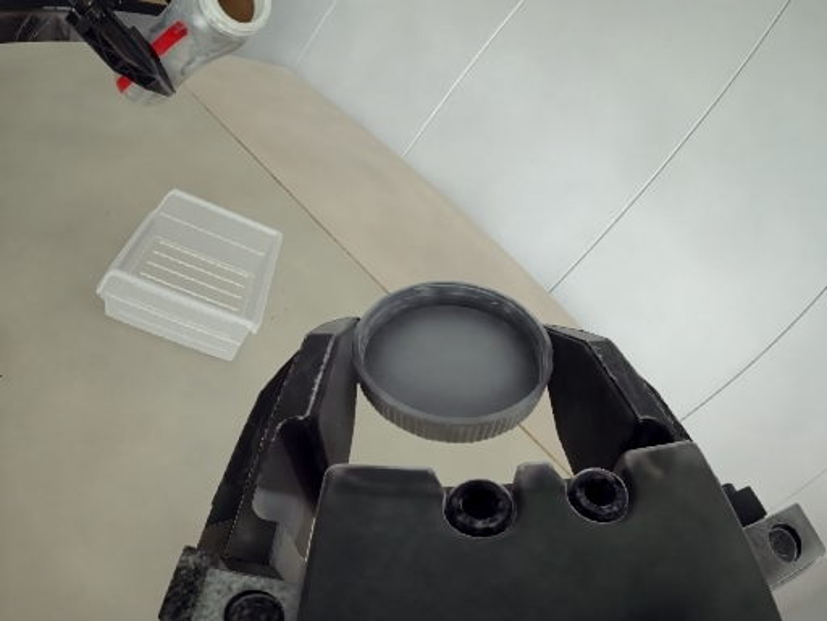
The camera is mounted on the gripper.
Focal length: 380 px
- Measured only along the gripper's pointing direction, how far away from the fingertips is the translucent box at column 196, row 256? Roughly is fine. Spell it out.
- fifteen centimetres
- The translucent box, relative to the gripper: left side or right side?
- left
